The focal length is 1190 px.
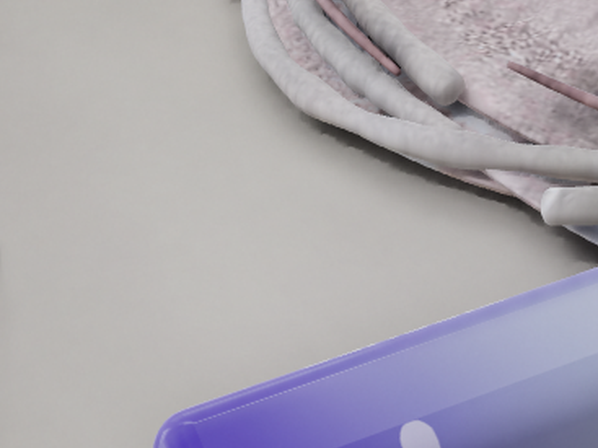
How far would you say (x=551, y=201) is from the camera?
9.25 inches

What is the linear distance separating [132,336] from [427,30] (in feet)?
0.35

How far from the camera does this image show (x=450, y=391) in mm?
158

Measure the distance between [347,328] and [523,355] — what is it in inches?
2.89

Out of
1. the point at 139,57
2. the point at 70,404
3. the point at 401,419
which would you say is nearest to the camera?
the point at 401,419

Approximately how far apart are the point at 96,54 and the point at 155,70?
0.02 meters

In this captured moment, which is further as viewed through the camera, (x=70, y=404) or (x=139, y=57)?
(x=139, y=57)

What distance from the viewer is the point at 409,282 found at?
0.24 metres

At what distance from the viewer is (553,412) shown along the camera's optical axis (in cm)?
15.7

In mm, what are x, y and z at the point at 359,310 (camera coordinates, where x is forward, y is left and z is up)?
(236, -12, -17)

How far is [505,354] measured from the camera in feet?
0.53

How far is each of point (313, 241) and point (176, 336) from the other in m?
0.04

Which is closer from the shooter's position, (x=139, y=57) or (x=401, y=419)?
(x=401, y=419)

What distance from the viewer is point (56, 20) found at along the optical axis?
322 mm

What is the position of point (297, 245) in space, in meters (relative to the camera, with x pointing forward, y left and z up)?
(0.251, 0.000, -0.004)

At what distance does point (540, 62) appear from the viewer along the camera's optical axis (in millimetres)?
272

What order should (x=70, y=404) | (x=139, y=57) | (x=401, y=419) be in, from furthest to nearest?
(x=139, y=57), (x=70, y=404), (x=401, y=419)

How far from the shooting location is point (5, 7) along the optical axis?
12.91 inches

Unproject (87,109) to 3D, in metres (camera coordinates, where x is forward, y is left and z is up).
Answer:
(0.291, 0.050, 0.027)

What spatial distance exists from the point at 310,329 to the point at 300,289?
12 millimetres

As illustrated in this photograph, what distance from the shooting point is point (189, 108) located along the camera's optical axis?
28.9 cm

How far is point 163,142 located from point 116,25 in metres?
0.05
